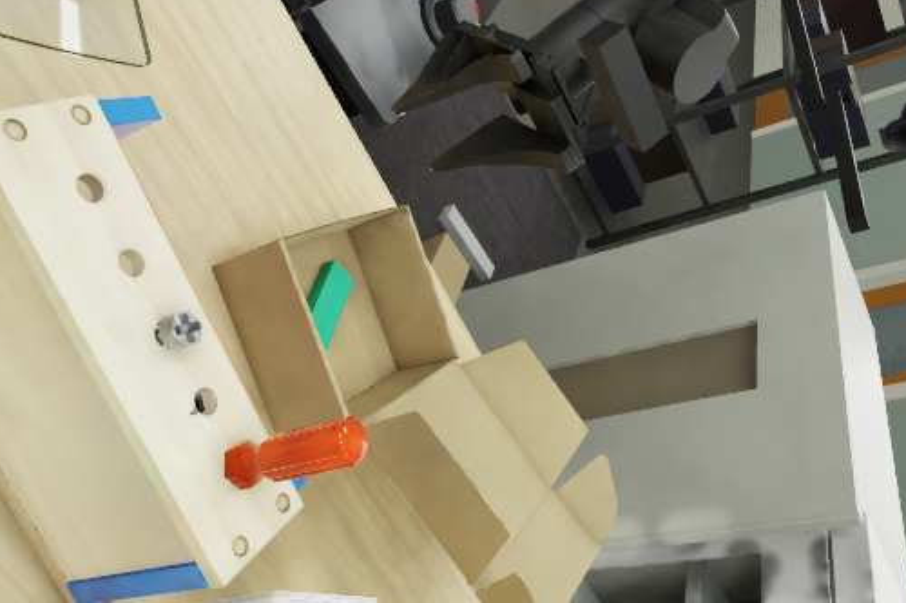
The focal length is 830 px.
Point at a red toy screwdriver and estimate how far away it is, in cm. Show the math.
Location: (290, 448)
Edge pixels: (290, 429), (301, 477)
Apparent size = √((301 - 290)² + (477 - 429)²) = 49 px
Real size ≈ 2.5 cm
Distance from the camera = focal length × real size / apparent size = 830 × 2.5 / 49 = 42.3 cm
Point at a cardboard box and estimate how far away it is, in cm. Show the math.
Location: (477, 444)
Edge pixels: (274, 241), (575, 592)
Apparent size = √((575 - 274)² + (592 - 241)²) = 462 px
Real size ≈ 36.8 cm
Distance from the camera = focal length × real size / apparent size = 830 × 36.8 / 462 = 66.1 cm
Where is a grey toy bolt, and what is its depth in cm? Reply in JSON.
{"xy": [183, 334], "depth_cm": 42.4}
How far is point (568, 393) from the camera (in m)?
1.778
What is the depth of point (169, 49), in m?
0.632
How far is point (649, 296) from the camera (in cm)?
189.5
